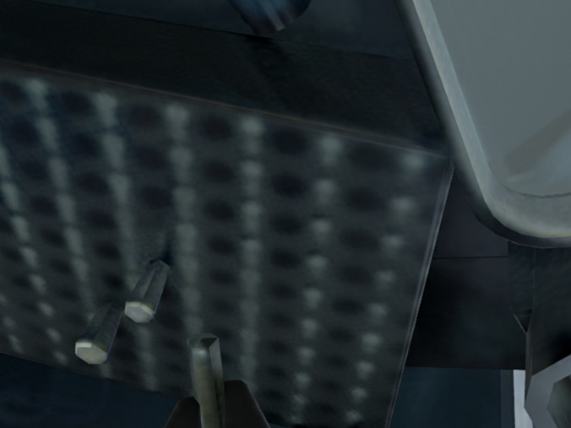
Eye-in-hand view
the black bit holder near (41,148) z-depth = 0.111 meters
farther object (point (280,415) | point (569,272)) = Point (280,415)
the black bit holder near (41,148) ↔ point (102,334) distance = 0.039 meters
